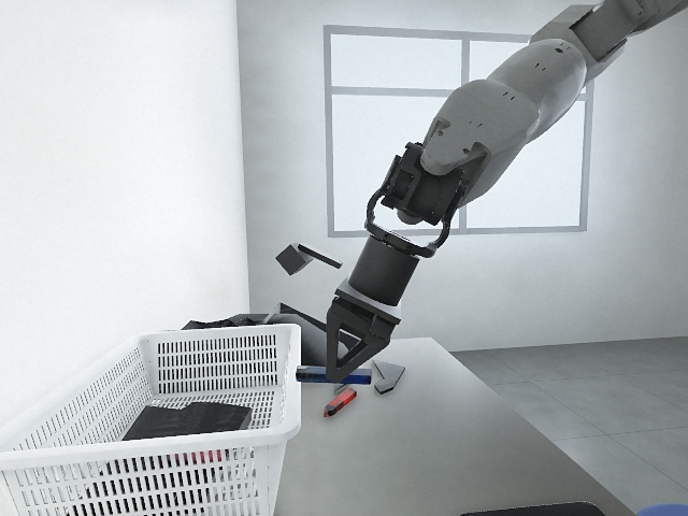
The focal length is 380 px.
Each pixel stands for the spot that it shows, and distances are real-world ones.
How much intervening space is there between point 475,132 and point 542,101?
0.429ft

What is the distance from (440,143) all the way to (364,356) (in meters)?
0.215

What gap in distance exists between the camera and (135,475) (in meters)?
0.371

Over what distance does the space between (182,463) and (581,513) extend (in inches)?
16.26

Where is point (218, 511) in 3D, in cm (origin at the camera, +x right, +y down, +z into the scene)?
(-13.7, 27.7, 41.6)

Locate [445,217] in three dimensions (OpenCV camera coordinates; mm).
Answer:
(98, -39, 366)

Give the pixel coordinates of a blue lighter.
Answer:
(314,374)

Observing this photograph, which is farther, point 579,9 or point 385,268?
point 579,9

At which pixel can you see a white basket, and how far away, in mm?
(96, 458), 344 mm

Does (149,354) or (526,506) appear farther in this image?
(149,354)

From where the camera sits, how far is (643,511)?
783 millimetres

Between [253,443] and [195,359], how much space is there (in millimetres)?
408

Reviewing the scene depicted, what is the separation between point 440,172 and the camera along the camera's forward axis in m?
0.339

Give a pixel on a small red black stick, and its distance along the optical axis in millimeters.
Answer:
[335, 402], 642 millimeters

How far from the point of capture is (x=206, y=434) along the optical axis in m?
0.364

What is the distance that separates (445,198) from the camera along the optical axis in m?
0.345

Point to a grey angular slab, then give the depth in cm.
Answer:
[387, 370], 78.3 cm

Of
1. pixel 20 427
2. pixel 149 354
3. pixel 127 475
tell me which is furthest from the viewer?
pixel 149 354

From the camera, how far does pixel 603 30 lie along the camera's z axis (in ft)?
1.735

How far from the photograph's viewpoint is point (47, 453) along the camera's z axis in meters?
0.343

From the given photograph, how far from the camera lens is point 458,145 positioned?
0.346 meters
